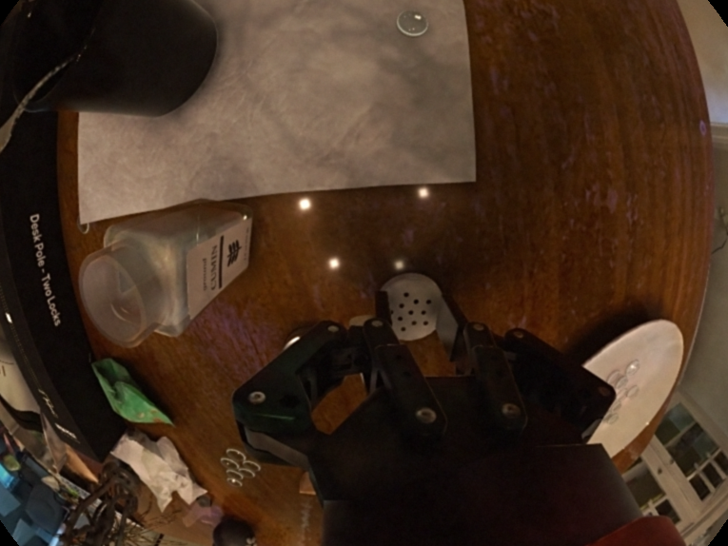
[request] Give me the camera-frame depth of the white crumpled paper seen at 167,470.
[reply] 24.4 cm
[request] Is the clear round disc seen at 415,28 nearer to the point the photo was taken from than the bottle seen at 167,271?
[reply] No
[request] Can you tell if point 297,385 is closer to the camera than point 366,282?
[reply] Yes
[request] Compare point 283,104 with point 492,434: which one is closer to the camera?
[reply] Point 492,434
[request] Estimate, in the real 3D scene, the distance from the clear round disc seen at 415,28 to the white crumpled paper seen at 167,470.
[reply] 45.4 cm
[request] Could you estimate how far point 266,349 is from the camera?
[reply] 20.6 cm
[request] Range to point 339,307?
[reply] 19.3 cm
